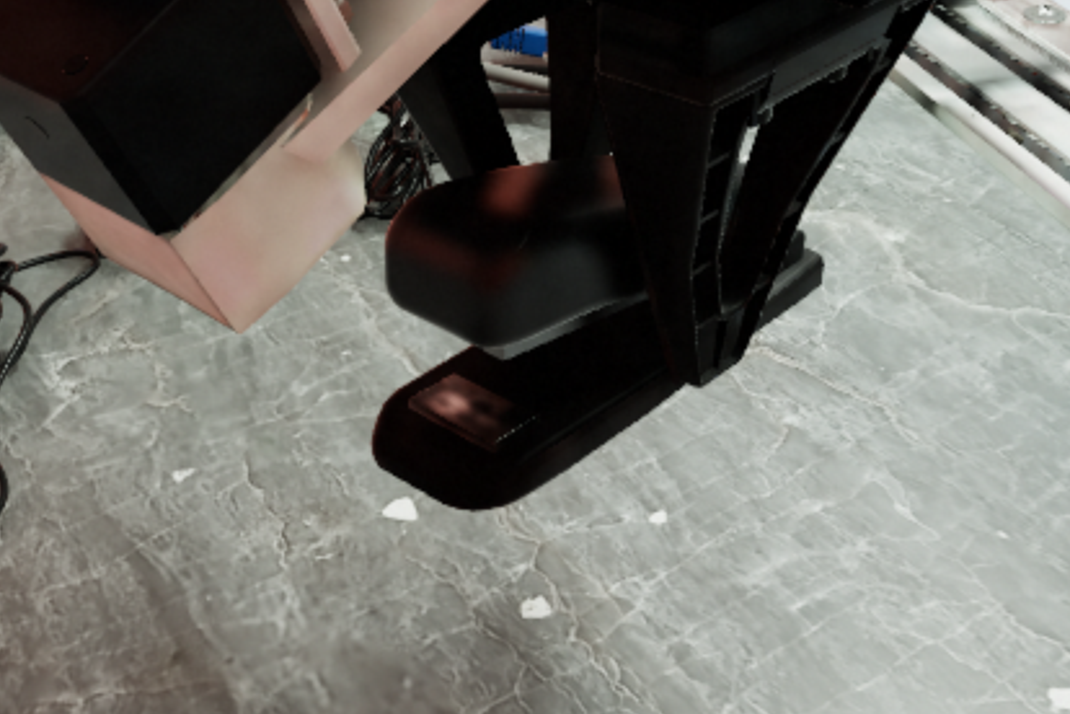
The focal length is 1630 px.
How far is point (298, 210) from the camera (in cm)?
20.6
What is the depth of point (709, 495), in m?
0.405
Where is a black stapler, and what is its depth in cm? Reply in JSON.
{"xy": [582, 337], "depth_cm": 29.7}
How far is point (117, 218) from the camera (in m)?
0.204
